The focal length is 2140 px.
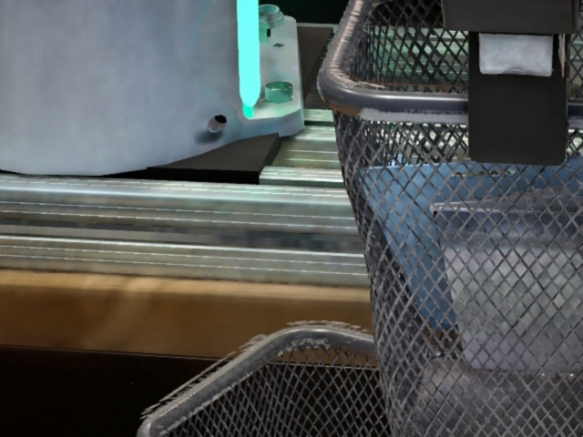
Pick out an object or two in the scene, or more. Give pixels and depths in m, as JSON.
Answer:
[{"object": "mesh basket", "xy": [451, 391], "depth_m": 0.517}]

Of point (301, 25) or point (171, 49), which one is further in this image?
point (301, 25)

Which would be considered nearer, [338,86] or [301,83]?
[338,86]

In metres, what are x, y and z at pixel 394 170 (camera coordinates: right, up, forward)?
(0.024, 0.011, 0.502)

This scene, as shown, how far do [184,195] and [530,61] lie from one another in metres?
0.436

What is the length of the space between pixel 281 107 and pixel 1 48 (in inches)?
5.04

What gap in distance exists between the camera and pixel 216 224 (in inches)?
34.45

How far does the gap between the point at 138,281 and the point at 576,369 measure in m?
0.339

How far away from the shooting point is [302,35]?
1.060 m

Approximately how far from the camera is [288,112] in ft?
3.055

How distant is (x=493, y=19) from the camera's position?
1.404 ft

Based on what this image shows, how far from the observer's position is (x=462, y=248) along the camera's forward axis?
0.497 meters

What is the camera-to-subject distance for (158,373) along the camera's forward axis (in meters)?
0.893

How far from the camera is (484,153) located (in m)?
0.476

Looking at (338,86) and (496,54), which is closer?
(496,54)

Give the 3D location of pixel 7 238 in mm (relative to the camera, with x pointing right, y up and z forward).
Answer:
(-118, -8, 895)

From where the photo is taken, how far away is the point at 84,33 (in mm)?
876

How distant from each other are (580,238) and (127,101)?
41.8 centimetres
